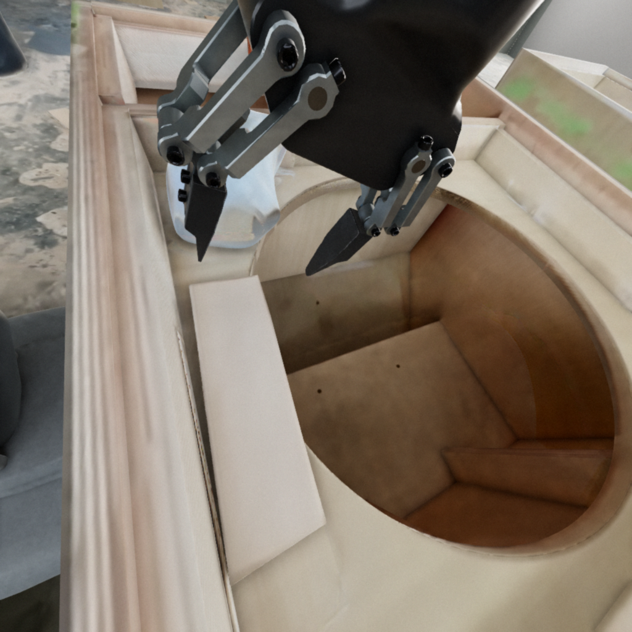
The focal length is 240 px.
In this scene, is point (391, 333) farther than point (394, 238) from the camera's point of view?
Yes

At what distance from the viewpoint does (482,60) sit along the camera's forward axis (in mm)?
67

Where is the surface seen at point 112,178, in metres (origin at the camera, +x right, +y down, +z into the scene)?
(-0.148, -0.100, 0.175)

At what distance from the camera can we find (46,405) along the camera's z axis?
1.415 feet

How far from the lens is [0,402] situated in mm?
309

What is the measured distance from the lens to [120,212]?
0.162 meters

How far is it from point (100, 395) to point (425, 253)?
2.154 ft

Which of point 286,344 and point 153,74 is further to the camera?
point 286,344

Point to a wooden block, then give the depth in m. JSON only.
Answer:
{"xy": [255, 507], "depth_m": 0.131}

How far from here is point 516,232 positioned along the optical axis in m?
0.356

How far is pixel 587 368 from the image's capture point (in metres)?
0.382

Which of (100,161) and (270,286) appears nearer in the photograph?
(100,161)

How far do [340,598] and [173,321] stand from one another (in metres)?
0.193

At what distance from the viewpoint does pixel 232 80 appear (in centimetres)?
6.3

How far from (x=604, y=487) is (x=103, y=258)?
0.423m

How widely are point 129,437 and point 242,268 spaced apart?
0.508ft

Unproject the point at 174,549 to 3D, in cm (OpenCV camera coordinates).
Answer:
(-5.5, 9.1, 9.3)

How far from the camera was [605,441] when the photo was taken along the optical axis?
0.376 meters
